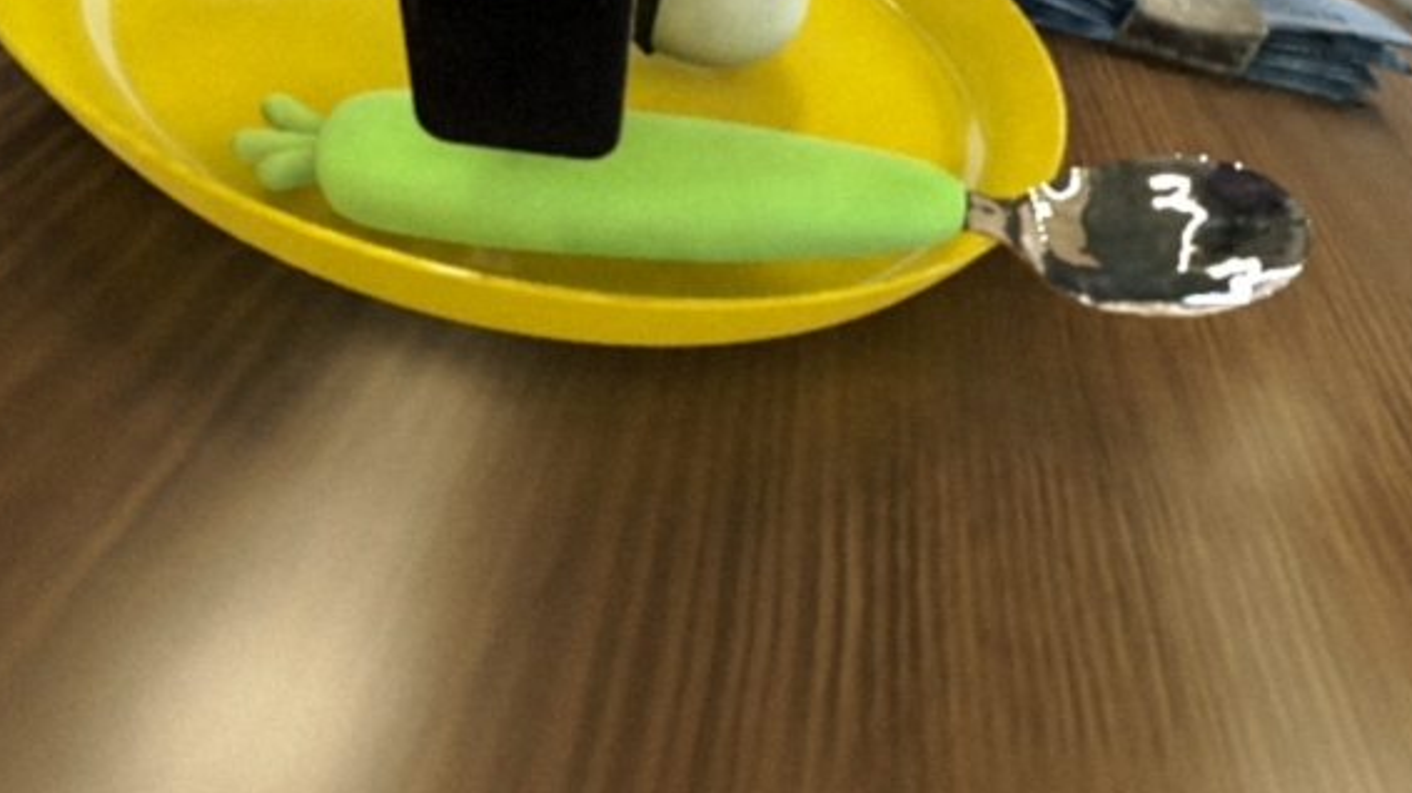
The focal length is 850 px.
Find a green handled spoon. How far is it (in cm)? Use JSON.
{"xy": [1138, 253], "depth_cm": 13.7}
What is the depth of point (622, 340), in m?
0.109
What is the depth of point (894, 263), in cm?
14.6
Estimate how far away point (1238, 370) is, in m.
0.162
